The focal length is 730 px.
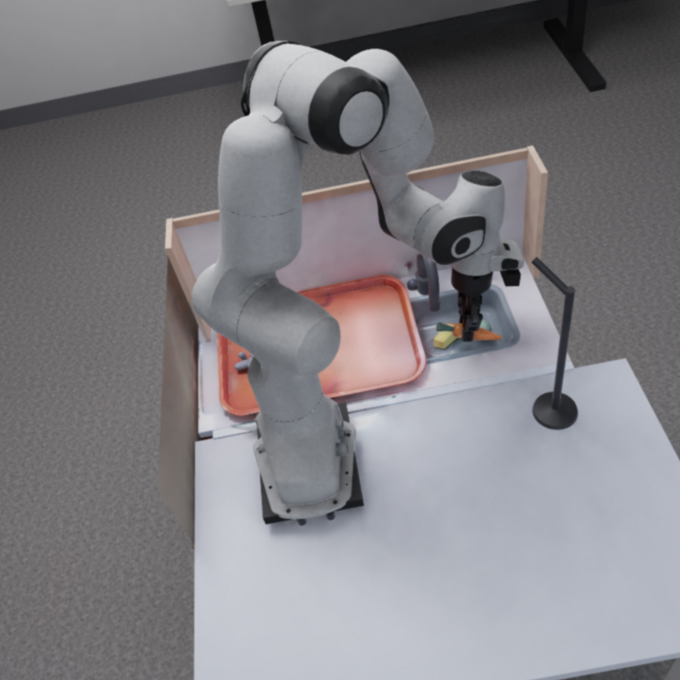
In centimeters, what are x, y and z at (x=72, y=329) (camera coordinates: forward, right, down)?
(272.2, -99.7, -3.8)

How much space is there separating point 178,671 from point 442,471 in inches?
40.09

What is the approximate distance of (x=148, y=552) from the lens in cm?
208.6

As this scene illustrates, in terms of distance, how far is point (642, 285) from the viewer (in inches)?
97.03

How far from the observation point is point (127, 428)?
2.38 metres

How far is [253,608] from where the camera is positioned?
3.864 ft

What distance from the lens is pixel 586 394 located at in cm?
134.8

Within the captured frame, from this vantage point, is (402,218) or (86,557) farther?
(86,557)

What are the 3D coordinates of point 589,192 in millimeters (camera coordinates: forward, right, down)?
(2808, 962, -569)

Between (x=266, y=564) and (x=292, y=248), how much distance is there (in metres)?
0.56

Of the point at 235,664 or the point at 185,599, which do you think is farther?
the point at 185,599

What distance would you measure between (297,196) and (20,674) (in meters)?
1.63

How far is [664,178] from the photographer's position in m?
2.80

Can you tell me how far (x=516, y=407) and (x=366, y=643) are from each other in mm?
496

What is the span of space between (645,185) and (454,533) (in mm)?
2063

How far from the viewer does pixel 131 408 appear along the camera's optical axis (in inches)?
95.91

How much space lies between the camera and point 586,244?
262.7cm

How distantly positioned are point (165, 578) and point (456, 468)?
1.09 m

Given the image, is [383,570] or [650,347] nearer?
[383,570]

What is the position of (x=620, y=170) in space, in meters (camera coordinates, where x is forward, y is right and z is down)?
(2.866, 1.103, -0.668)

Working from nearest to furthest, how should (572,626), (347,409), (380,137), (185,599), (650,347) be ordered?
(380,137), (572,626), (347,409), (185,599), (650,347)

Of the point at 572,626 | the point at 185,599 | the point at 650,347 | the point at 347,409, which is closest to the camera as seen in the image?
the point at 572,626

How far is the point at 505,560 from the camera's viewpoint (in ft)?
3.84
